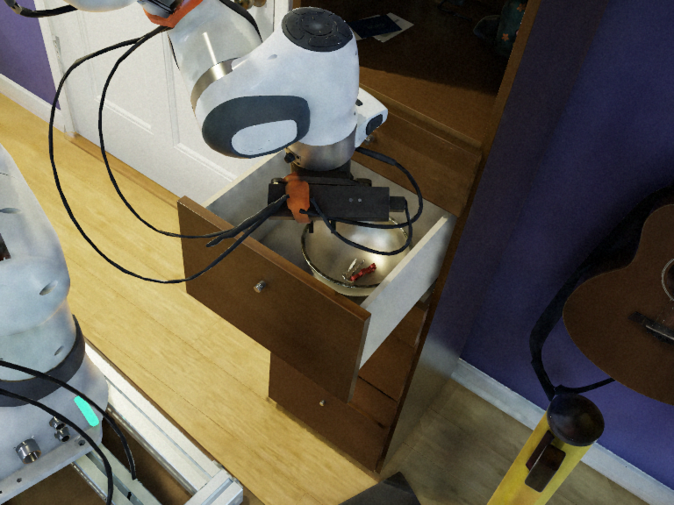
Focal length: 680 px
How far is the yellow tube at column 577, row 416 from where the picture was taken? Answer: 0.780 m
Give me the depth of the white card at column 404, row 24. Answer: 1.180 m
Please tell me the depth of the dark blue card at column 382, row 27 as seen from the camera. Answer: 1.162 m
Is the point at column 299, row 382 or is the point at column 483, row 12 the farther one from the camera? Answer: the point at column 299, row 382
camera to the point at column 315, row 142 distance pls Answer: 0.747 m
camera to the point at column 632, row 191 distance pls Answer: 1.332 m
